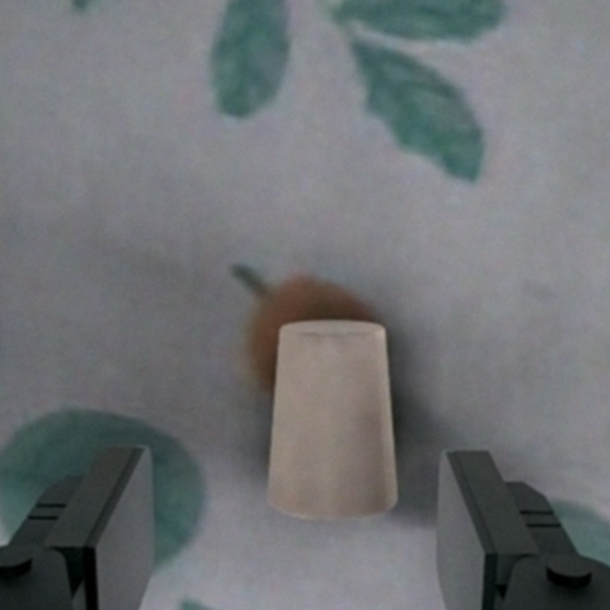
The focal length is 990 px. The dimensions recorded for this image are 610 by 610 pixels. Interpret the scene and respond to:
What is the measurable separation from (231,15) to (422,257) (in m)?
0.047

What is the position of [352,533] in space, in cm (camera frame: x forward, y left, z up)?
(16.8, -0.8, -3.9)

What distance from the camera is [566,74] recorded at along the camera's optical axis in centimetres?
15.0

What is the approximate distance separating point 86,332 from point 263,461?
1.42 inches

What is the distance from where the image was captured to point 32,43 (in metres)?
0.152

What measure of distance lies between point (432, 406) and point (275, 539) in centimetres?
3.6

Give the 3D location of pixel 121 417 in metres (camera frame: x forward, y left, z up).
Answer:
(0.165, 0.031, -0.019)

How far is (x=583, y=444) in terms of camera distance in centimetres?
16.4

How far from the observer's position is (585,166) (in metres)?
0.154

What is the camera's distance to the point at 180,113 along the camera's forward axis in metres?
0.154

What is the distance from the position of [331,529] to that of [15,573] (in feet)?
0.231

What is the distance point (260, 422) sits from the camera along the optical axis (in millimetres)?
164

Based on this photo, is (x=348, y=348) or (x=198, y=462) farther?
(x=198, y=462)

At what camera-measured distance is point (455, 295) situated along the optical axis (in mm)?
159

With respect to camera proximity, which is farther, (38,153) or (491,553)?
(38,153)

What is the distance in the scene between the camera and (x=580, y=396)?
0.163 m

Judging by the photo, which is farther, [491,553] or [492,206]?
[492,206]

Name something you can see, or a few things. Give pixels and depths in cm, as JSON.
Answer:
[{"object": "small white tapered cylinder", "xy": [331, 435], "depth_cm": 14.4}]
